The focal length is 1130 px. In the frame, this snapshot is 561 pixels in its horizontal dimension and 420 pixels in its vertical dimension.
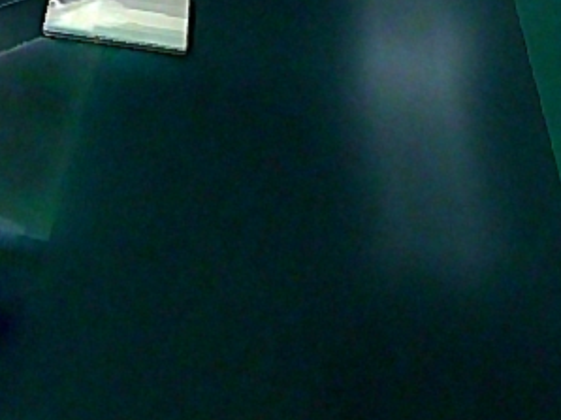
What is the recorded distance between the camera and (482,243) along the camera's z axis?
3.643 ft

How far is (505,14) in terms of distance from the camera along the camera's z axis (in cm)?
141.1

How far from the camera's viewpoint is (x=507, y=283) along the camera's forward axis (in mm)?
1079

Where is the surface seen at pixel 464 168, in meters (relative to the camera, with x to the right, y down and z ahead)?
(0.189, -0.043, 1.185)

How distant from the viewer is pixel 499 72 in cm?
132.0

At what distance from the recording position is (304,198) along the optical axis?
1.103 m

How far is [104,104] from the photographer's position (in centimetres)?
113.9

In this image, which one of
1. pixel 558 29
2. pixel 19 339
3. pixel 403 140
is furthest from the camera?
pixel 558 29

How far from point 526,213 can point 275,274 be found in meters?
0.286

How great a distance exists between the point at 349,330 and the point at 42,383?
27.4 centimetres

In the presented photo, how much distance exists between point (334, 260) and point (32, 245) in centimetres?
27.7

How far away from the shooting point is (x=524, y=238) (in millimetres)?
1128

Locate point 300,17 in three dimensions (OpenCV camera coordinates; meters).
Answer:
(0.023, -0.224, 1.318)

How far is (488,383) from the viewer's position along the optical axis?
38.92 inches

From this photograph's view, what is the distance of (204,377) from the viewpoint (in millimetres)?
927

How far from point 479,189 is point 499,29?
30.1cm

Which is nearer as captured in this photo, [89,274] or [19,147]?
[89,274]

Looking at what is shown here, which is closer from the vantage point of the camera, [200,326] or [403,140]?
[200,326]

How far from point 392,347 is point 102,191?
11.94 inches

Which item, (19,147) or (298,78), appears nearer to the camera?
(19,147)

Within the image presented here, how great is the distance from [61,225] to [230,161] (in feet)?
0.638

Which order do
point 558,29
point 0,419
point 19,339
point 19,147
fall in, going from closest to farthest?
point 0,419, point 19,339, point 19,147, point 558,29

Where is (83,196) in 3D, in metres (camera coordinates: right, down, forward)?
(-0.184, -0.012, 1.042)
